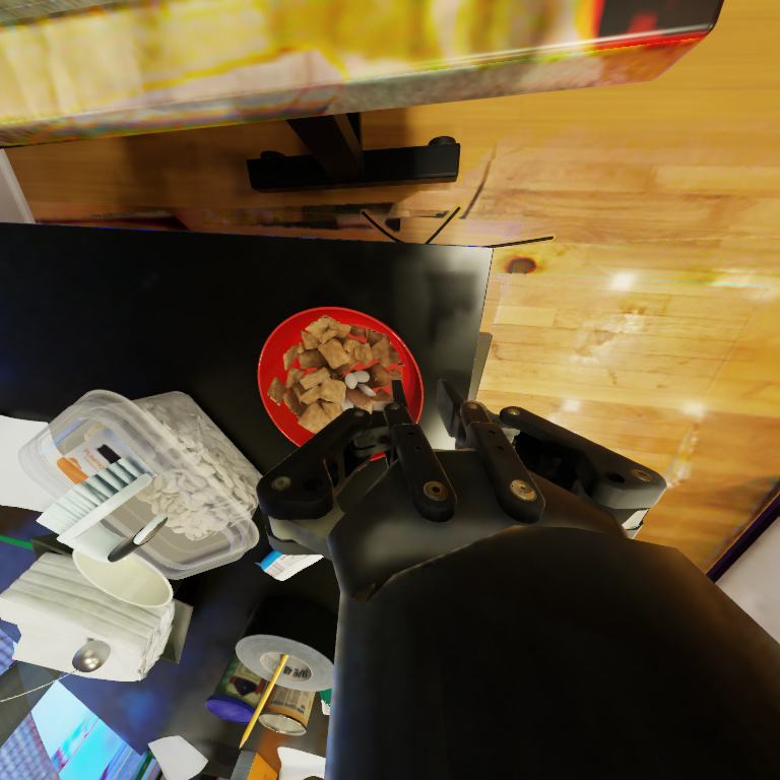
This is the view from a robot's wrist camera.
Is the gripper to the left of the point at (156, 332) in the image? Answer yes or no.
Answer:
no
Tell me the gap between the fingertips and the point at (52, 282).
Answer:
approx 13.2 inches
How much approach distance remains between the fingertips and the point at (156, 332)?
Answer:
3.3 inches forward.
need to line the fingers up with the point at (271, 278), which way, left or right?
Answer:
Should be left.
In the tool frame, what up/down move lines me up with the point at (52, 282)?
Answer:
Move the gripper 2.6 inches up.
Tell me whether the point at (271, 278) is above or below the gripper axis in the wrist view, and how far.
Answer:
2.8 inches up.
